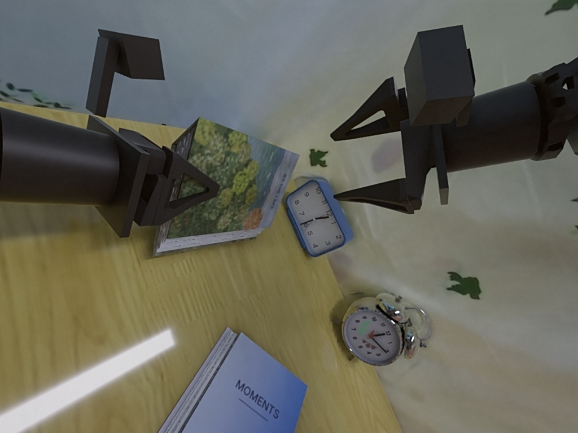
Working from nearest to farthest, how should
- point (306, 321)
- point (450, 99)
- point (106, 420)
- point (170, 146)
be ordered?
point (450, 99), point (106, 420), point (170, 146), point (306, 321)

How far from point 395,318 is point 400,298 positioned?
3.7 centimetres

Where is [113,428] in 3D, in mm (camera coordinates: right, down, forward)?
(-158, 191, 203)

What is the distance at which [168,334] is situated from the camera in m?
0.260

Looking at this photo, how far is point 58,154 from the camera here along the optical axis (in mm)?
139

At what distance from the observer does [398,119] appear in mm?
230

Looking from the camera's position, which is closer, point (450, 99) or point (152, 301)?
point (450, 99)

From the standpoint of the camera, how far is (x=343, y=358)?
433mm

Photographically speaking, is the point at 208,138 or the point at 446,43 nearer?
the point at 446,43

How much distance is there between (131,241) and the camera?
0.900 ft

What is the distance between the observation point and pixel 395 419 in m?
0.462

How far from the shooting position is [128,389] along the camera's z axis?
220 mm

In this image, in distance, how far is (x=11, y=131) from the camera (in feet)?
0.407

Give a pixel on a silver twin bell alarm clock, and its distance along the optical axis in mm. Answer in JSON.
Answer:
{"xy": [372, 323], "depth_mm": 408}

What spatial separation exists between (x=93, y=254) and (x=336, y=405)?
421mm

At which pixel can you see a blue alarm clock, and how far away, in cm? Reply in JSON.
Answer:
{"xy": [309, 214], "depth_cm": 47.3}

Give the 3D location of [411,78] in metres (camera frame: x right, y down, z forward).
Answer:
(0.073, -0.083, 0.135)

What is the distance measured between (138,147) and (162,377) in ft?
0.776

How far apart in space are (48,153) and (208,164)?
11.7 cm
